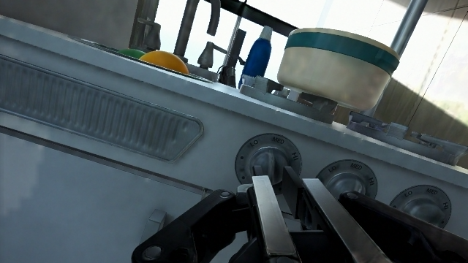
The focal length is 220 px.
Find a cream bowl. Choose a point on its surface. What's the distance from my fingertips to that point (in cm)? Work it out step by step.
Where the fingertips would meet: at (271, 177), depth: about 16.9 cm
Cream bowl: at (335, 58), depth: about 20.5 cm
Forward = object depth - fingertip depth = 20.5 - 16.9 = 3.6 cm
Right of the fingertips: about 6.7 cm
Down from the fingertips: about -10.6 cm
Total distance = sqrt(forward^2 + right^2 + down^2) = sqrt(3.6^2 + 6.7^2 + (-10.6)^2) = 13.0 cm
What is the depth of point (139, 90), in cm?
17.8
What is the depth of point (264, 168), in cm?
17.9
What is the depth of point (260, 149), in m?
0.186
